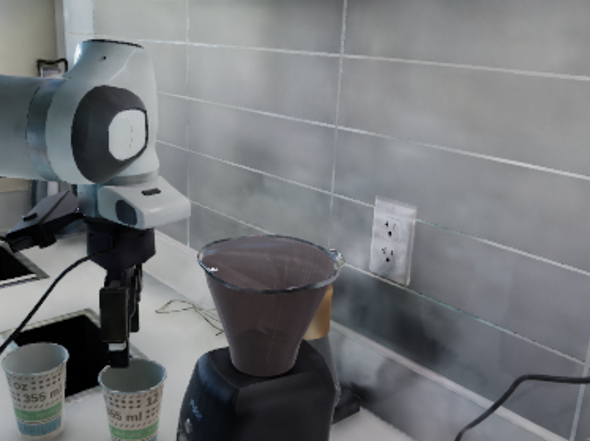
(1) Estimate the true distance between the point at x=480, y=16 and the coffee grinder @ x=280, y=396. I need it in inches. Roughly is fine. Spell it out.
Solution: Nineteen inches.
(2) between the patterned paper cup @ x=136, y=410 and the point at x=248, y=111 which is further from camera
Solution: The point at x=248, y=111.
(3) Give the depth of the coffee grinder @ x=280, y=396 relative to the camera. I need it in inches. Roughly is fine. Spell it out.
Solution: Twenty-five inches.
(4) Which is nearer to us in this shot, the translucent brown cone @ x=257, y=270 or the point at x=423, y=429?
Solution: The translucent brown cone @ x=257, y=270.
(5) What's the distance from my viewpoint to the point at x=521, y=44 (inches)? Roughly is fine. Spell it out.
Solution: Twenty-nine inches.
